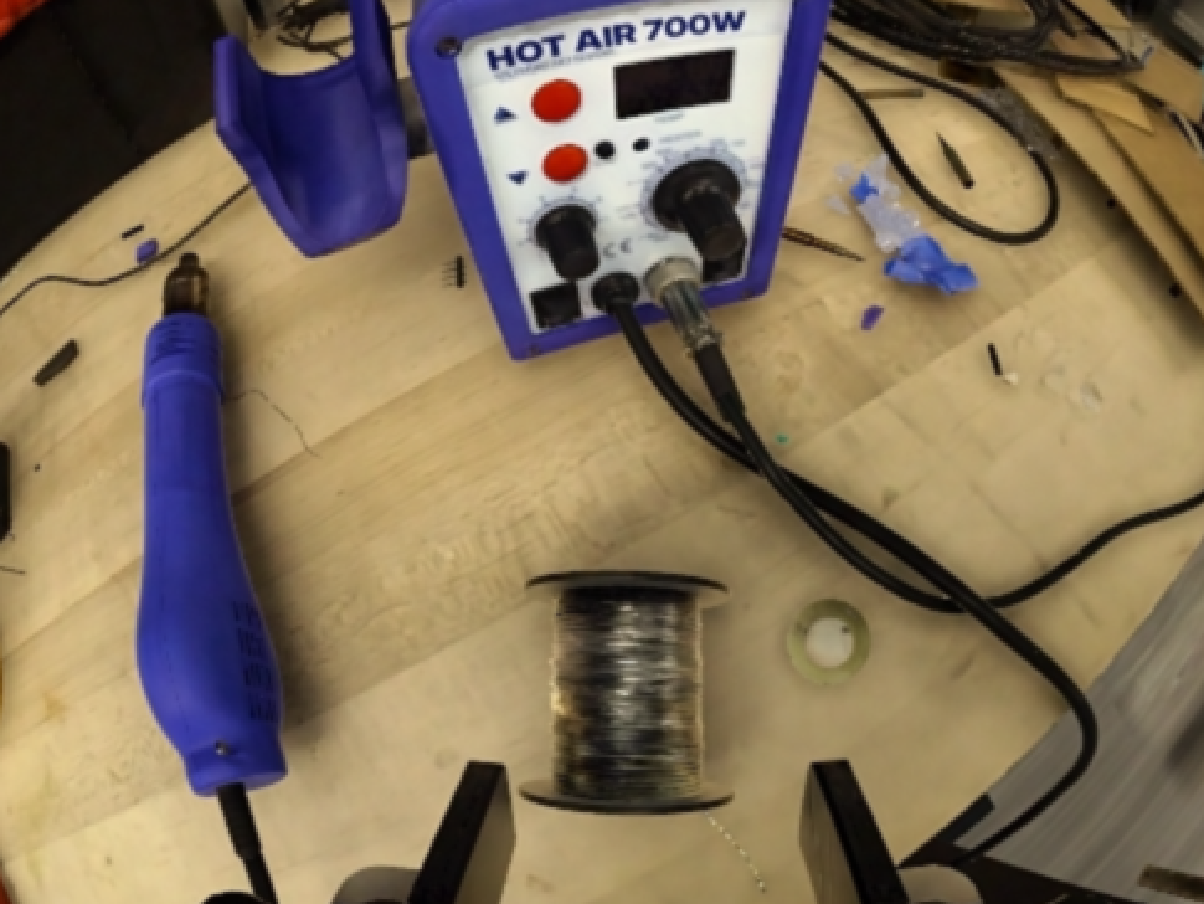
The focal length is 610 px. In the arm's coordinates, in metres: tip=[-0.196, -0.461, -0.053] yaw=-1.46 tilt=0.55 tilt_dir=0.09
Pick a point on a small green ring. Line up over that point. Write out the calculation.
Small green ring: pixel (845, 644)
Spot straight below the gripper: (656, 780)
Gap right in the picture ≈ 0.059 m
Gap up in the picture ≈ 0.034 m
Picture right, in the arm's axes = (cos(yaw), sin(yaw)) = (cos(-1.46), sin(-1.46)) = (0.111, -0.994)
Picture up, in the arm's axes = (-sin(yaw), cos(yaw)) = (0.994, 0.111)
Move = gap right · picture right + gap up · picture up = 0.059 · (0.111, -0.994) + 0.034 · (0.994, 0.111) = (0.040, -0.055) m
New position = tip + move = (-0.196, -0.461) + (0.040, -0.055) = (-0.156, -0.516) m
Distance to move = √(0.040² + (-0.055)²) = 0.068 m
Lined up already (within 0.02 m)? 0.068 ≥ 0.02, so no
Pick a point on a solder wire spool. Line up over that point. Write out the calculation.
Solder wire spool: pixel (631, 718)
Spot straight below the gripper: (656, 780)
Gap right in the picture ≈ -0.005 m
Gap up in the picture ≈ 0.015 m
Picture right, in the arm's axes = (cos(yaw), sin(yaw)) = (cos(-1.46), sin(-1.46)) = (0.111, -0.994)
Picture up, in the arm's axes = (-sin(yaw), cos(yaw)) = (0.994, 0.111)
Move = gap right · picture right + gap up · picture up = -0.005 · (0.111, -0.994) + 0.015 · (0.994, 0.111) = (0.014, 0.007) m
New position = tip + move = (-0.196, -0.461) + (0.014, 0.007) = (-0.182, -0.454) m
Distance to move = √(0.014² + 0.007²) = 0.016 m
Lined up already (within 0.02 m)? 0.016 < 0.02, so yes
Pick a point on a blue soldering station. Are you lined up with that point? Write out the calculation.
Blue soldering station: pixel (659, 165)
Spot straight below the gripper: (656, 780)
Gap right in the picture ≈ 0.002 m
Gap up in the picture ≈ 0.153 m
Picture right, in the arm's axes = (cos(yaw), sin(yaw)) = (cos(-1.46), sin(-1.46)) = (0.111, -0.994)
Picture up, in the arm's axes = (-sin(yaw), cos(yaw)) = (0.994, 0.111)
Move = gap right · picture right + gap up · picture up = 0.002 · (0.111, -0.994) + 0.153 · (0.994, 0.111) = (0.152, 0.015) m
New position = tip + move = (-0.196, -0.461) + (0.152, 0.015) = (-0.044, -0.446) m
Distance to move = √(0.152² + 0.015²) = 0.153 m
Lined up (within 0.02 m)? 0.153 ≥ 0.02, so no
